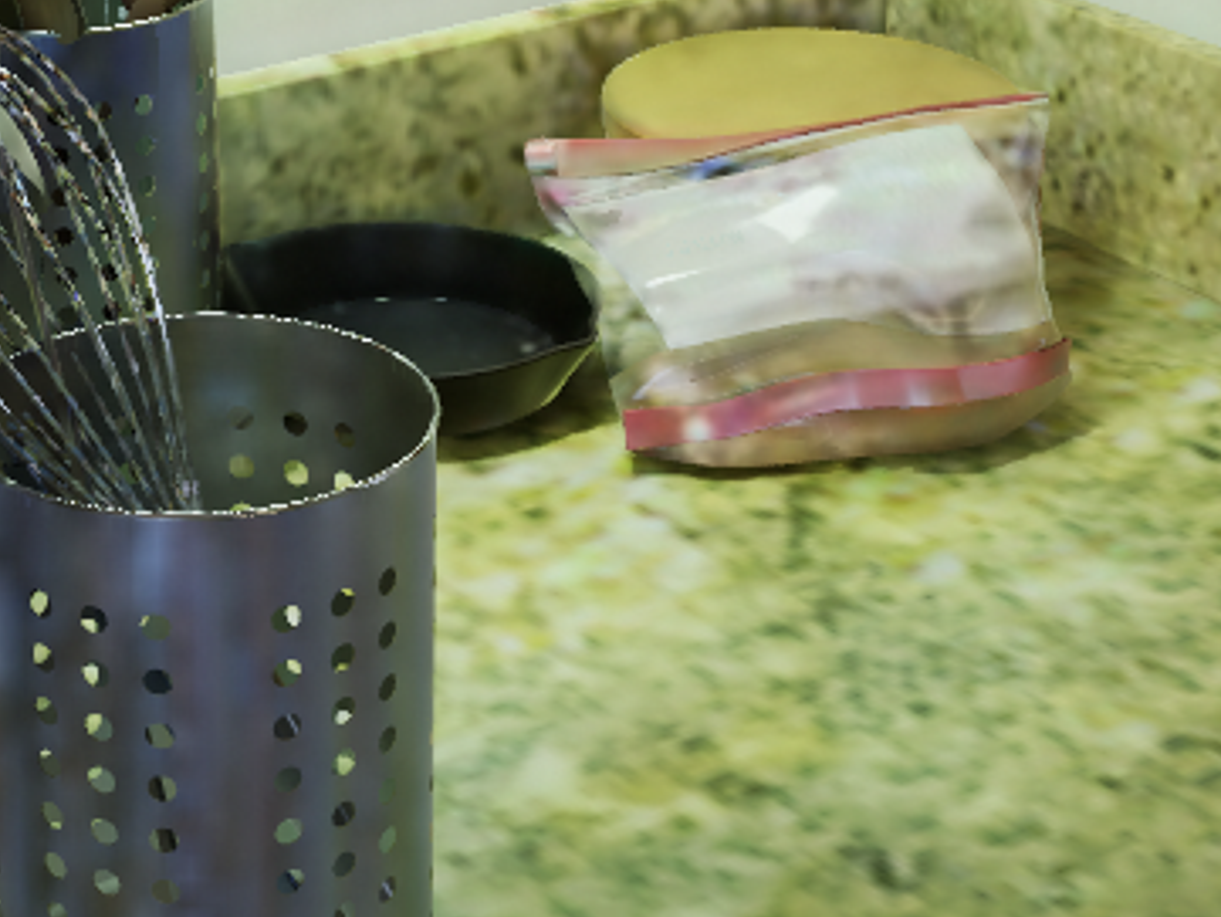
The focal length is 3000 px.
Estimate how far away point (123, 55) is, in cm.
103.3
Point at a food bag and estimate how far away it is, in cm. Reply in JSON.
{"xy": [793, 262], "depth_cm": 113.4}
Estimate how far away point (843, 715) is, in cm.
97.0
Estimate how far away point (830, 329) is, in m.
1.134
